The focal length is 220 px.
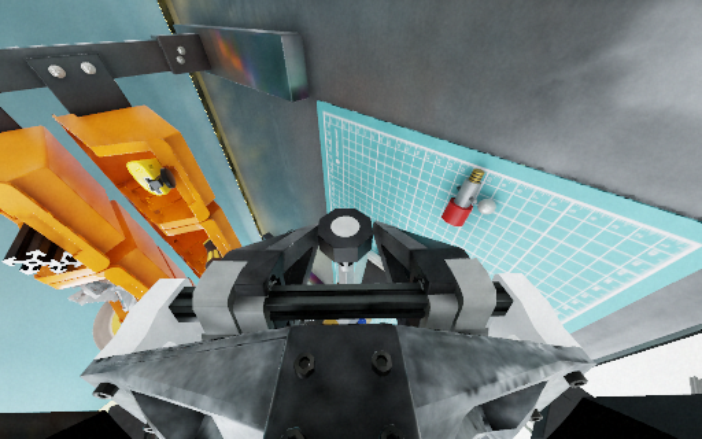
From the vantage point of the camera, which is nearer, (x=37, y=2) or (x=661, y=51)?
(x=661, y=51)

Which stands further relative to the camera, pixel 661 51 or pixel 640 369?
pixel 640 369

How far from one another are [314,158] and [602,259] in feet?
0.967

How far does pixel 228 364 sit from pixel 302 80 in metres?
0.259

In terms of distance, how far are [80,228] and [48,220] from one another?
0.029 metres

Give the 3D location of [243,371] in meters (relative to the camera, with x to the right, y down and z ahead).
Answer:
(-0.025, 0.036, 0.051)

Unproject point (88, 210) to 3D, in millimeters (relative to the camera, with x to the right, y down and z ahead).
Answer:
(-253, -9, 208)

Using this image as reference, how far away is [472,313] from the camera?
0.262 feet

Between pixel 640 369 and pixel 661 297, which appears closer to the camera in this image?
pixel 661 297

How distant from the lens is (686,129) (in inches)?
3.74

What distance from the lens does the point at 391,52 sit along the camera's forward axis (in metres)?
0.164

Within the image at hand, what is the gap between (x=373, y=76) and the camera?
18.3 centimetres

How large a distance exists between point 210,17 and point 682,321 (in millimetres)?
559

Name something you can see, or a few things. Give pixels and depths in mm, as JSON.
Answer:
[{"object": "orange bin", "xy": [85, 228], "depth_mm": 209}, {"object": "yellow utility knife", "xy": [151, 166], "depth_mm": 205}, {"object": "black octagonal knob", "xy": [344, 244], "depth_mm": 140}, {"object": "black aluminium profile", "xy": [23, 244], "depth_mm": 182}]

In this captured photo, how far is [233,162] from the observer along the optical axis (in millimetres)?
605

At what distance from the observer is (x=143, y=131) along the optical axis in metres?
0.231

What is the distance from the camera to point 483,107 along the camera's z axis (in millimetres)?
142

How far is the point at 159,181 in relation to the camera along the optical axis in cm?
20.4
